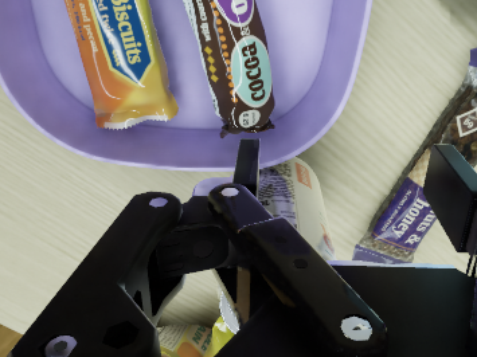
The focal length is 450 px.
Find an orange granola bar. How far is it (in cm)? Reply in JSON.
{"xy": [121, 8], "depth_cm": 21.0}
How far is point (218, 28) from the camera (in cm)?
21.1
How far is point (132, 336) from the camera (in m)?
0.080
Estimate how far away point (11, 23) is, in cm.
22.5
